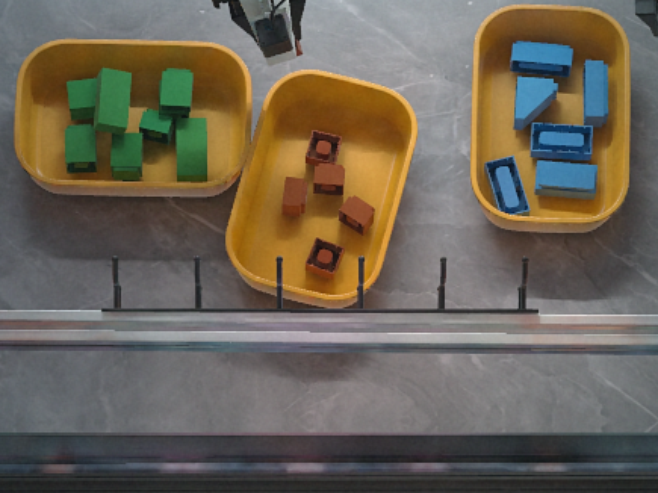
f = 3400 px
Q: Camera-to-blue toy brick at pixel <561, 59> range, in meters?
A: It's 3.60 m away.
Q: Measure the straight-line distance from pixel <353, 191> to the reddish-brown toy brick at pixel <353, 210>. Give it in meters.
A: That's roughly 0.05 m.
Q: What's the camera's distance to the small green toy brick at pixel <152, 132>, in meters?
A: I'd estimate 3.58 m.
Q: Distance of the reddish-brown toy brick at pixel <353, 210> from the lens, in meters?
A: I'd estimate 3.54 m.
Q: For this image, determine the depth of pixel <536, 47>. Give it in meters.
A: Somewhere near 3.61 m.
Q: Does the long green toy brick at pixel <195, 147> lie beyond 7 m of the camera? True or false?
A: false
Q: Need depth of pixel <224, 247> from the camera. Give it in meters.
A: The depth is 3.56 m.
Q: distance from camera to pixel <515, 396>, in meters?
A: Depth: 3.51 m.
